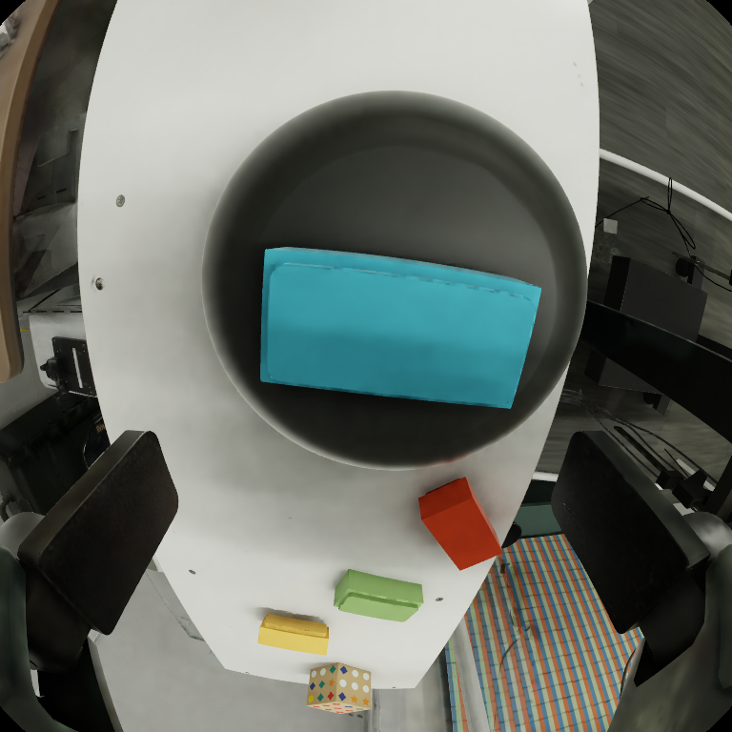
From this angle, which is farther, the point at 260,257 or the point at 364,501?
the point at 364,501

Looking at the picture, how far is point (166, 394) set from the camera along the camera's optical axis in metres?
0.182

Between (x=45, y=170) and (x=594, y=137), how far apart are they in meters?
1.158

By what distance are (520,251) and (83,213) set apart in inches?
8.93

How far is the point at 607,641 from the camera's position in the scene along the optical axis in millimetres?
626

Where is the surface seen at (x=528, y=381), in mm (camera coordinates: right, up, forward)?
(52, -5, 102)

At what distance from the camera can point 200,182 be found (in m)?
0.140

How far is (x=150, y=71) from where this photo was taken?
0.373 ft

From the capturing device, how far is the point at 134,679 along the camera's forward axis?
0.547 metres

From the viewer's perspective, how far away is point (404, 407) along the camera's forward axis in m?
0.105

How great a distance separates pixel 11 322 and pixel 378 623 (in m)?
0.541

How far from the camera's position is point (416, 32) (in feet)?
0.365

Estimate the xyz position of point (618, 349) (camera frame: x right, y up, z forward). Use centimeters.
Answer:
(46.2, 3.1, 51.5)

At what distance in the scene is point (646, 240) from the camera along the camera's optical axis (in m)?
0.884

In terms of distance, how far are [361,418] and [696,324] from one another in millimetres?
1329

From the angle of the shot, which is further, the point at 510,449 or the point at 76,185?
the point at 76,185

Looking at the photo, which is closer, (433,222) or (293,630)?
(433,222)
